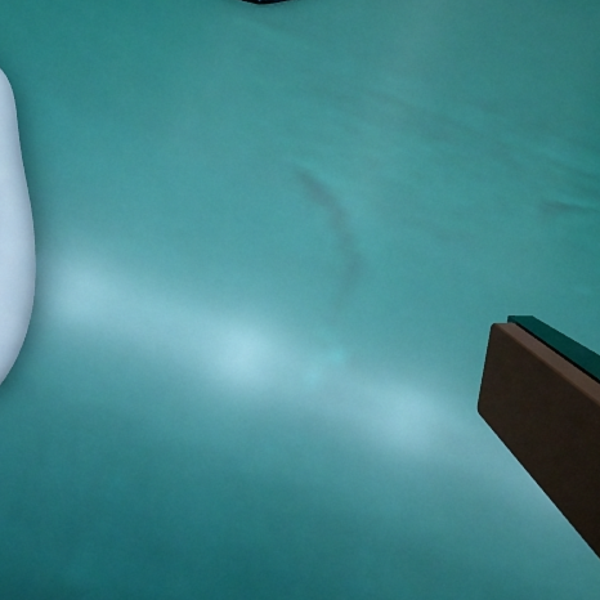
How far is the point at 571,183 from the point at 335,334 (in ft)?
0.294

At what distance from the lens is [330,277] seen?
0.165 meters

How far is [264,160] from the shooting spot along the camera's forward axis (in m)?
0.168

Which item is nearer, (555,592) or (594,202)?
(555,592)

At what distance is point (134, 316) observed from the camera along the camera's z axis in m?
0.155

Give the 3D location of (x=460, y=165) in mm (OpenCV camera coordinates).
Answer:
(49, -42, 177)

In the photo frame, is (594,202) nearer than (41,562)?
No

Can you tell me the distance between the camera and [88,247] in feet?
0.514

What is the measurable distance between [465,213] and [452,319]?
3.4 centimetres

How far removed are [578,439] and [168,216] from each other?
0.418ft

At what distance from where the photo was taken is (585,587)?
161mm

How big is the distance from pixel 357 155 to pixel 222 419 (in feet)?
0.294

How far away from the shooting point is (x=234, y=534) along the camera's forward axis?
0.491 feet

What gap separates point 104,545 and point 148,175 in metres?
0.106

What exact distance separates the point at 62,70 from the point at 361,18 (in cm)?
9.5

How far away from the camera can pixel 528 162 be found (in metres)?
0.180

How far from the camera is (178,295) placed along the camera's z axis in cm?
15.8

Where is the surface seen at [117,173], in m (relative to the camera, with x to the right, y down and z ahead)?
(-0.054, -0.038, 0.162)

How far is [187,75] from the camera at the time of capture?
170mm

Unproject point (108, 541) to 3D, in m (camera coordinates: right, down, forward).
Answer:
(-0.052, 0.066, 0.145)
